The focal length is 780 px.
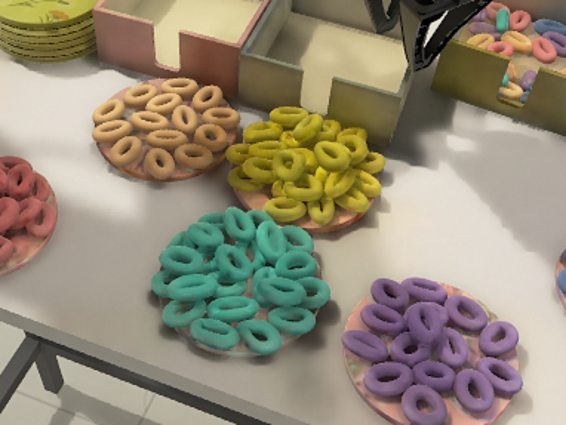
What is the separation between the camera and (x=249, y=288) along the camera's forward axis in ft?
1.562

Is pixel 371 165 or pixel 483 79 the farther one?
pixel 483 79

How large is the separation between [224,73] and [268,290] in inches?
7.60

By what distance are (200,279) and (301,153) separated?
0.377ft

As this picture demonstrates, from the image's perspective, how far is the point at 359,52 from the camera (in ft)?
2.038

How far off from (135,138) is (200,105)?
0.056 metres

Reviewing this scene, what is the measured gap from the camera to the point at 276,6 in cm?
59.8

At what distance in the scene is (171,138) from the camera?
545 millimetres

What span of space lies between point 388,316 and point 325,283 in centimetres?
4.2

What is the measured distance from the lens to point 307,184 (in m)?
0.516

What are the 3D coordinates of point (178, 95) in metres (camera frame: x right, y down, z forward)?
(-0.076, -0.085, 0.570)

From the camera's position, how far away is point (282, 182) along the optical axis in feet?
1.712

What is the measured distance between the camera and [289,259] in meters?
0.477

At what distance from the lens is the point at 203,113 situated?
0.561m

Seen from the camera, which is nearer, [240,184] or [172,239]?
[172,239]

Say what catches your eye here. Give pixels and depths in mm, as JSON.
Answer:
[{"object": "yellow box", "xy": [457, 71], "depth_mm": 590}, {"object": "round pink floral disc", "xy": [454, 424], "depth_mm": 428}, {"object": "pink box", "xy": [212, 19], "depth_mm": 636}]

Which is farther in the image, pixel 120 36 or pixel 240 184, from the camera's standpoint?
pixel 120 36

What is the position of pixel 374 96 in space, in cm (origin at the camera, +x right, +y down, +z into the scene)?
(6.2, -7.9, 54.0)
